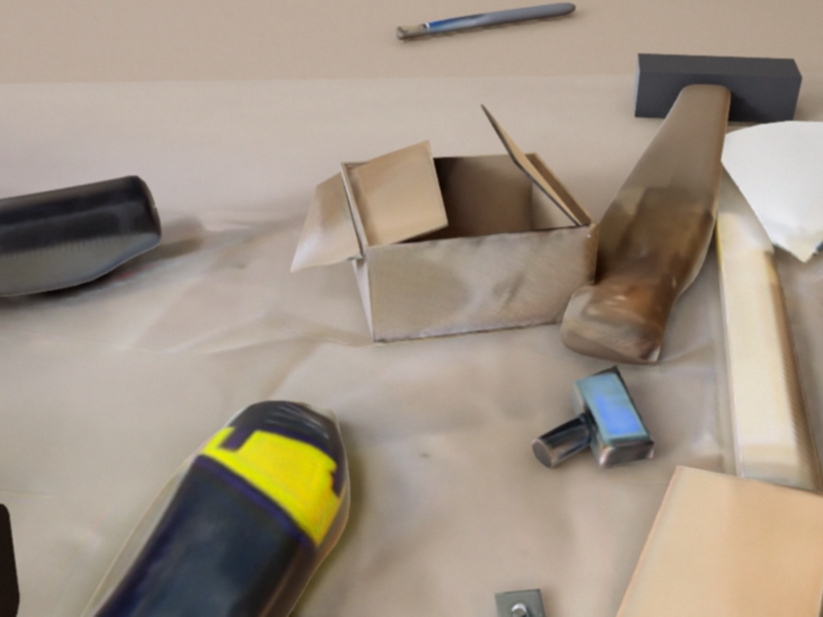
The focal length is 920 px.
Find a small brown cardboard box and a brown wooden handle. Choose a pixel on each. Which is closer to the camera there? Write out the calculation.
Small brown cardboard box: pixel (430, 212), depth ≈ 31.9 cm
Brown wooden handle: pixel (675, 207), depth ≈ 36.3 cm
Comparison: 31.9 < 36.3
Closer to the camera: small brown cardboard box
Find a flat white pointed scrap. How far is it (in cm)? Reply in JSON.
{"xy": [820, 184], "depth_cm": 40.4}
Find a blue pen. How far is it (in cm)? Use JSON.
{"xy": [520, 12], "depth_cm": 59.0}
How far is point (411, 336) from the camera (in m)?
0.329
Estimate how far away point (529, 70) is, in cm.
53.4
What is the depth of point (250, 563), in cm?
23.2
